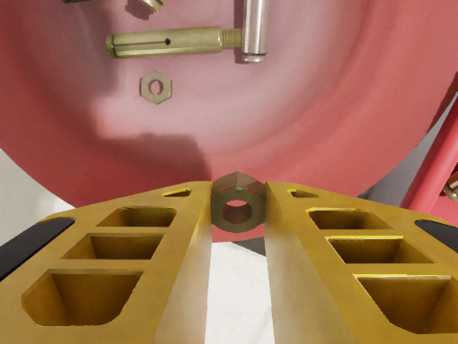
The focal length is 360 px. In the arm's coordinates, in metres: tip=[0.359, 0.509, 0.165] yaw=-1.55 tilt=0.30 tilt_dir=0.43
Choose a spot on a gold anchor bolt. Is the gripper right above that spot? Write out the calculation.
Gold anchor bolt: pixel (164, 38)
Going straight down, the gripper lands at: (254, 132)
Gap right in the image ≈ -0.040 m
Gap up in the image ≈ 0.040 m
Image right, in the arm's axes = (cos(yaw), sin(yaw)) = (cos(-1.55), sin(-1.55)) = (0.021, -1.000)
Image up, in the arm's axes = (-sin(yaw), cos(yaw)) = (1.000, 0.021)
Move = gap right × image right + gap up × image up = -0.040 × (0.021, -1.000) + 0.040 × (1.000, 0.021) = (0.039, 0.041) m
New position = tip + move = (0.359, 0.509) + (0.039, 0.041) = (0.398, 0.550) m
Length of the move = √(0.039² + 0.041²) = 0.057 m
Lined up (within 0.02 m)? 0.057 ≥ 0.02, so no
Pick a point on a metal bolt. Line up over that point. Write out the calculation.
Metal bolt: pixel (260, 19)
Going straight down, the gripper lands at: (254, 132)
Gap right in the image ≈ 0.001 m
Gap up in the image ≈ 0.047 m
Image right, in the arm's axes = (cos(yaw), sin(yaw)) = (cos(-1.55), sin(-1.55)) = (0.021, -1.000)
Image up, in the arm's axes = (-sin(yaw), cos(yaw)) = (1.000, 0.021)
Move = gap right × image right + gap up × image up = 0.001 × (0.021, -1.000) + 0.047 × (1.000, 0.021) = (0.047, 0.000) m
New position = tip + move = (0.359, 0.509) + (0.047, 0.000) = (0.406, 0.509) m
Length of the move = √(0.047² + 0.000²) = 0.047 m
Lined up already (within 0.02 m)? 0.047 ≥ 0.02, so no
